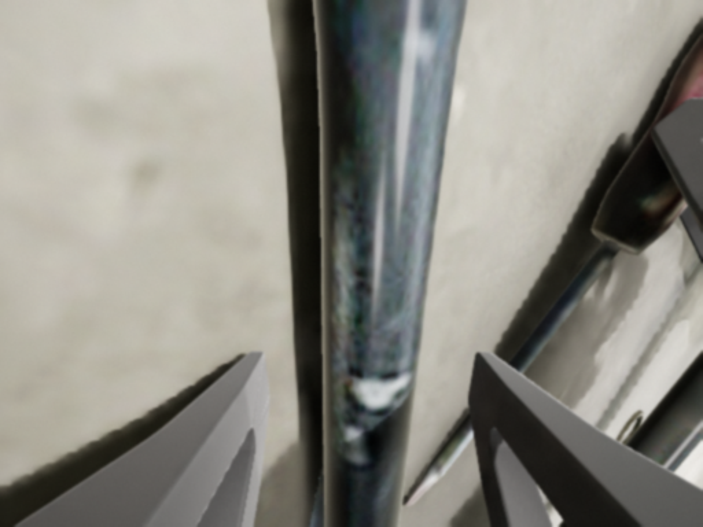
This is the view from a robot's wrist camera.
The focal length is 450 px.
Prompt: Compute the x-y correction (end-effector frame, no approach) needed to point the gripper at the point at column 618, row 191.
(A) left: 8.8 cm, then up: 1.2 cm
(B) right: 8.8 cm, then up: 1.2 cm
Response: B

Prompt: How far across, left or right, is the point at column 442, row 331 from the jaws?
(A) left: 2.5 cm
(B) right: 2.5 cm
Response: B

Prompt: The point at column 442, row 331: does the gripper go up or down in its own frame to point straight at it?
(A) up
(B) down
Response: B

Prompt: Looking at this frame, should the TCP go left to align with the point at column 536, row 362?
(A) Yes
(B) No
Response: B

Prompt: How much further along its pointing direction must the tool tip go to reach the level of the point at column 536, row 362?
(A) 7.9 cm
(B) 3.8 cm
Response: A

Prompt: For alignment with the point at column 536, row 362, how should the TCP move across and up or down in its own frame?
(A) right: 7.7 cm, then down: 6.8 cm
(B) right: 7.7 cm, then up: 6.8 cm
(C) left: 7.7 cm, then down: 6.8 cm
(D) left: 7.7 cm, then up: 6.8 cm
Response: A

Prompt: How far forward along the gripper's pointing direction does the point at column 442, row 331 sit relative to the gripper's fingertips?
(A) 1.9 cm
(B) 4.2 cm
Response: B

